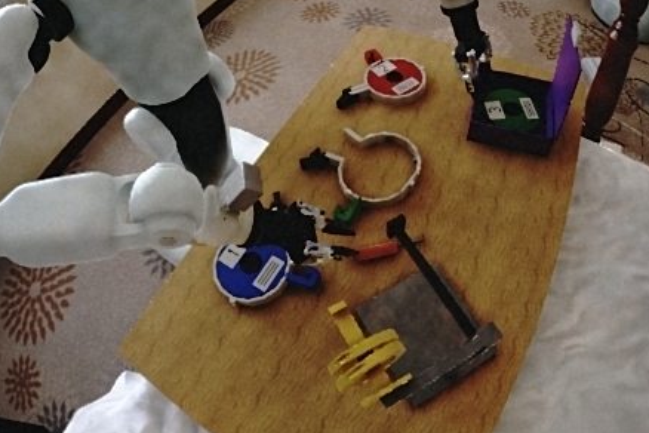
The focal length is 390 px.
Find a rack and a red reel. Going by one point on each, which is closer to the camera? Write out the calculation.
Rack: at (443, 350), depth: about 51.4 cm
Red reel: at (412, 73), depth: about 84.1 cm
Depths: 51.4 < 84.1
Answer: rack
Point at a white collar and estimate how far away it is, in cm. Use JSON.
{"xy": [233, 300], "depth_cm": 61.6}
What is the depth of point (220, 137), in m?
0.994
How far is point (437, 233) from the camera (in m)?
0.636
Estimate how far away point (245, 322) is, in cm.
61.4
